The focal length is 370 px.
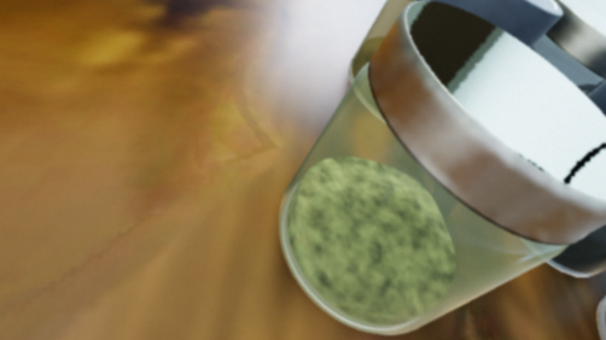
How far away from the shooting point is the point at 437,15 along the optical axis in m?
0.100

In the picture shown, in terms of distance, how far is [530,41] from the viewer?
0.173 m

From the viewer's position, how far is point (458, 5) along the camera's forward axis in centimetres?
16.3

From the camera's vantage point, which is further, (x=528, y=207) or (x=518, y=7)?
(x=518, y=7)

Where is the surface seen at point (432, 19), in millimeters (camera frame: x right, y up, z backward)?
(35, 40, -96)

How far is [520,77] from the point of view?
0.097 m

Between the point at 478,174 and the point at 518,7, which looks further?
the point at 518,7

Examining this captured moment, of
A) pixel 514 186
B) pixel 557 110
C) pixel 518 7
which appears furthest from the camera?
pixel 518 7

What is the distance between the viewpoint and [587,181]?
73 millimetres

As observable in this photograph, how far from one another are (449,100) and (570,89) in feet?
0.215

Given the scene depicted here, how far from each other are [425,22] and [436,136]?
35 mm

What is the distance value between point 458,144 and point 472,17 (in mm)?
63

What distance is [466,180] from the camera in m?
0.074

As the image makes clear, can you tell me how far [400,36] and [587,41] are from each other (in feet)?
0.566

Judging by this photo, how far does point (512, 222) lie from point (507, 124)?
0.068ft

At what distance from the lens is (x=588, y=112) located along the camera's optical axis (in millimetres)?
102

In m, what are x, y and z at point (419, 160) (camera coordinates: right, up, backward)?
(0.026, 0.002, -0.079)

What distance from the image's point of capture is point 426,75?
75 millimetres

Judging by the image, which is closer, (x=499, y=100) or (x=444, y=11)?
(x=499, y=100)

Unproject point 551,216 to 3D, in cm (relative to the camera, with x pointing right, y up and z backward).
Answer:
(5.1, -0.9, -7.2)

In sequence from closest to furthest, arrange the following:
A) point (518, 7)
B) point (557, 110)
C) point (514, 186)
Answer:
point (514, 186) → point (557, 110) → point (518, 7)

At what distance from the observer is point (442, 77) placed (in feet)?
0.246
